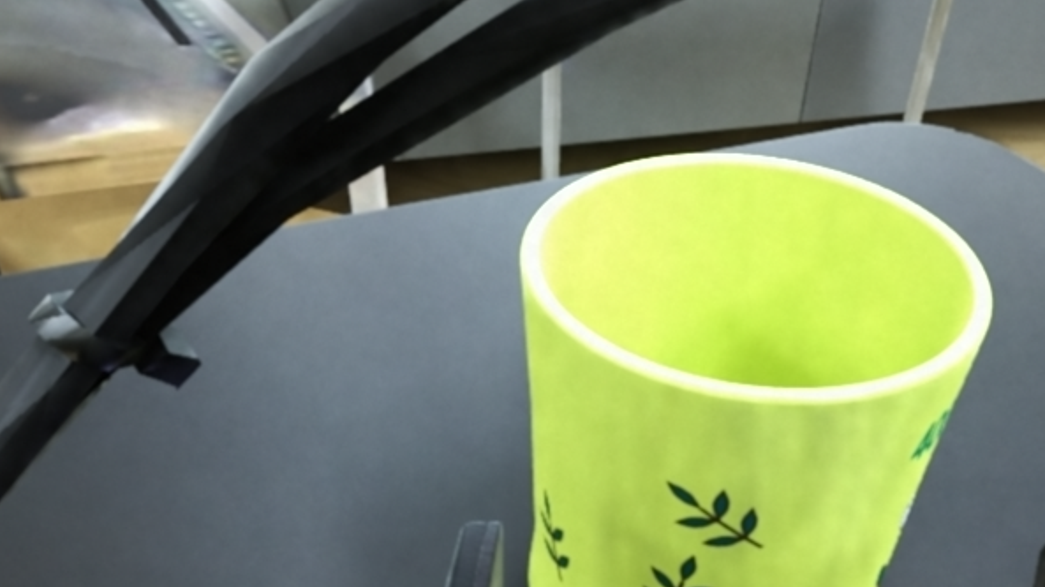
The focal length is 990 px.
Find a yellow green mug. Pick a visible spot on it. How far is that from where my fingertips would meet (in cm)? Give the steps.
Where the fingertips would meet: at (759, 553), depth ≈ 17.6 cm
Yellow green mug: at (728, 289), depth ≈ 23.6 cm
Ahead = object depth - fingertip depth = 23.6 - 17.6 = 6.0 cm
Right of the fingertips ≈ 0.2 cm
Down from the fingertips ≈ -5.5 cm
Distance = √(ahead² + right² + down²) = √(6.0² + 0.2² + (-5.5)²) = 8.1 cm
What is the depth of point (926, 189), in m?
0.423
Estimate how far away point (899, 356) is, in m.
0.214
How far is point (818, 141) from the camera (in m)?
0.456
